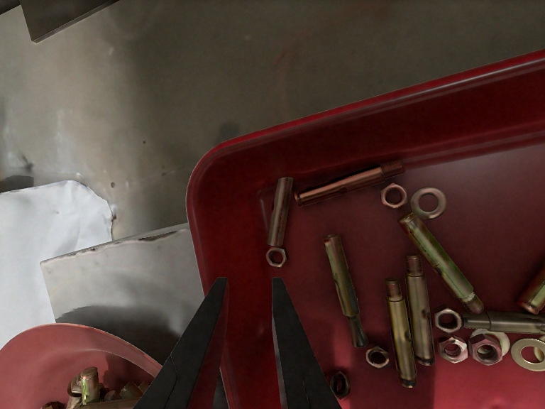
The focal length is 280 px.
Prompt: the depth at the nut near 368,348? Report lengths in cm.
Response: 15.2 cm

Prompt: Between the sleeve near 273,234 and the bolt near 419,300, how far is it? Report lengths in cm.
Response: 7.8 cm

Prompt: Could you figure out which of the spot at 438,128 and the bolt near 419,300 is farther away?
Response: The bolt near 419,300

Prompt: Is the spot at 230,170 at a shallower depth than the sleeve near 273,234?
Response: Yes

